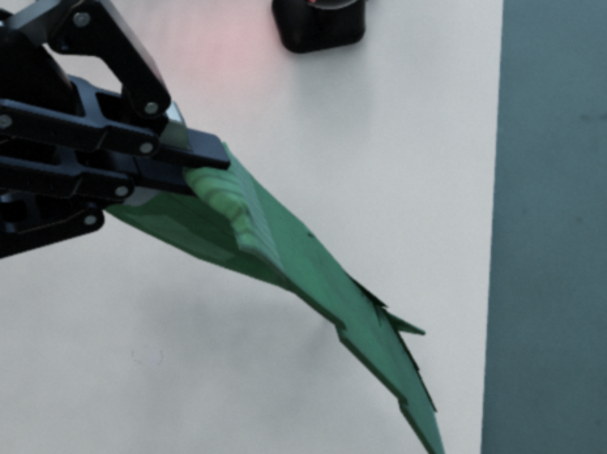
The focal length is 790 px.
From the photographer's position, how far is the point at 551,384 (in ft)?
5.018

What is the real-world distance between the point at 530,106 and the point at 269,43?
1041 millimetres

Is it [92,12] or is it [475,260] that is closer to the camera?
[92,12]

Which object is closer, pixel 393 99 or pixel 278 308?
pixel 278 308

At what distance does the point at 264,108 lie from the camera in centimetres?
85.5

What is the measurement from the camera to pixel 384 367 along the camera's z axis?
437 millimetres

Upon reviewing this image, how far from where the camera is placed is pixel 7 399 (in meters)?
0.722

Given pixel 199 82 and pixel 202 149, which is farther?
pixel 199 82

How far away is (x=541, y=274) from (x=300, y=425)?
1.014 metres

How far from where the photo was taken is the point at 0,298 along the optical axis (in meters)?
0.757

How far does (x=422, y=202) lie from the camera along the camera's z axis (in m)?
0.826

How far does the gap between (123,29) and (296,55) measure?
0.618m

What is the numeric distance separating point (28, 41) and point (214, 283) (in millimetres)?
521

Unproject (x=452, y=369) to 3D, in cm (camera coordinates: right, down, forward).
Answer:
(14.4, 13.8, 76.1)

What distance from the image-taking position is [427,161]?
33.26 inches

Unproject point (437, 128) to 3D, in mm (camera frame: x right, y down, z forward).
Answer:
(148, -109, 861)

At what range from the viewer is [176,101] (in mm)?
850

